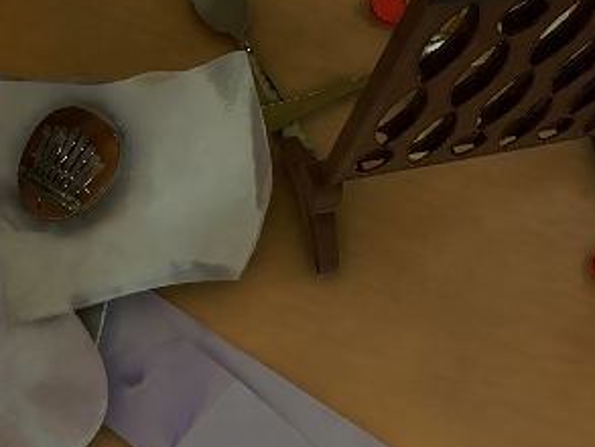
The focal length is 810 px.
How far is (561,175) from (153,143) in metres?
0.326

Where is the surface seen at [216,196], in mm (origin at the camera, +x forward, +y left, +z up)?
(525, 52, 17)

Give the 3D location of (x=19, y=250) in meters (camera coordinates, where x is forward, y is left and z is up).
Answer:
(0.491, 0.165, -0.017)

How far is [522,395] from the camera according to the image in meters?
0.557

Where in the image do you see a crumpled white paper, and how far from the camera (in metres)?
[197,147], 0.511 metres

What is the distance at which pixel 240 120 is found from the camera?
514mm

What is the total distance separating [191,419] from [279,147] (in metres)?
0.206

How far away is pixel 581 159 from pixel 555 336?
15.6cm

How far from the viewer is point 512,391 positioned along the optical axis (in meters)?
0.556

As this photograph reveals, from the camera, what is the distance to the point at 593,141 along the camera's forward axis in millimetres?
654

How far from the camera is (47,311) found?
480 mm

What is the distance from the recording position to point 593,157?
0.652m

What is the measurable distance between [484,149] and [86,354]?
29.3 cm

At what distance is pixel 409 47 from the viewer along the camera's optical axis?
39.6 centimetres

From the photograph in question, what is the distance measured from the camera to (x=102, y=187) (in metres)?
0.496
